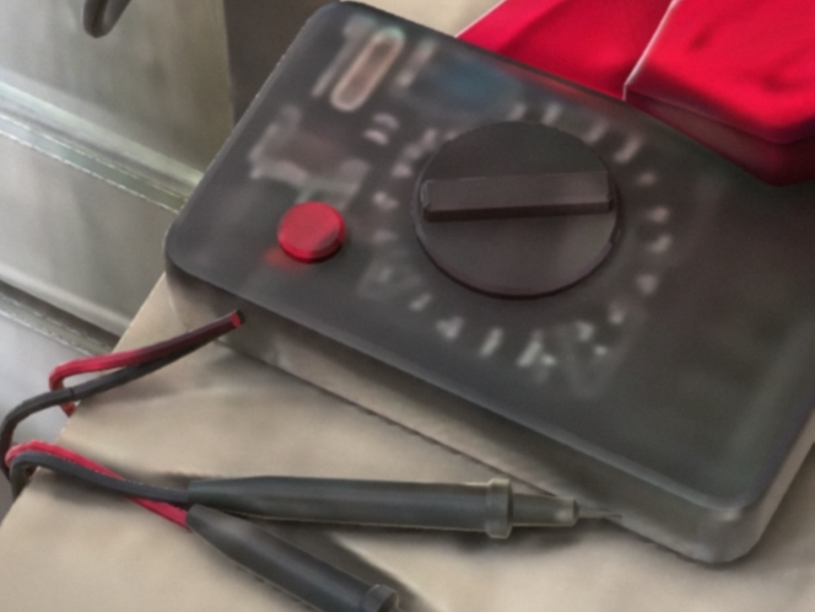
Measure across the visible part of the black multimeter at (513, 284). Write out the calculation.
Physical size ≈ 7.8 cm
Edge pixels: (441, 442), (602, 92)
Size in pixels = √((602 - 441)² + (442 - 92)²) = 385 px
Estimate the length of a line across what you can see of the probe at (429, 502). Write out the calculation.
Physical size ≈ 8.0 cm
Edge pixels: (189, 482), (622, 518)
Size in pixels = √((622 - 189)² + (518 - 482)²) = 434 px
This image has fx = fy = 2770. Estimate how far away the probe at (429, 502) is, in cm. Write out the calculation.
Distance = focal length · physical size / size in pixels = 2770 · 8.0 / 434 = 51.1 cm
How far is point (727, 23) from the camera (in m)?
0.541
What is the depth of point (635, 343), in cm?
51.0
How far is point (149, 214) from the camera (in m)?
1.078
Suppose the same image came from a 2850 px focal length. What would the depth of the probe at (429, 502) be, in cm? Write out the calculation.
Distance = focal length · physical size / size in pixels = 2850 · 8.0 / 434 = 52.5 cm
